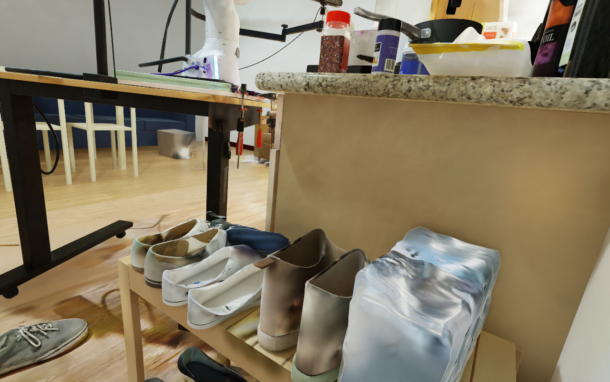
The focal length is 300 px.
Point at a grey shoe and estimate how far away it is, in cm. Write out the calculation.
Position in the image: (52, 344)
Opposite edges: (34, 324), (46, 358)
Apparent size = √((46 − 34)² + (358 − 324)²) = 36 px
True size ≈ 10.8 cm
Distance = focal length × true size / apparent size = 300 × 10.8 / 36 = 90.0 cm
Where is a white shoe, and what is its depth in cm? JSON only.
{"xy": [212, 310], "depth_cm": 41.8}
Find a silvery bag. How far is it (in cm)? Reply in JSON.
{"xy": [420, 337], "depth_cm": 25.4}
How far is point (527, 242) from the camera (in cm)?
46.2
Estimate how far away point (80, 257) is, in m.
1.440
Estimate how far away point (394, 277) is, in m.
0.334
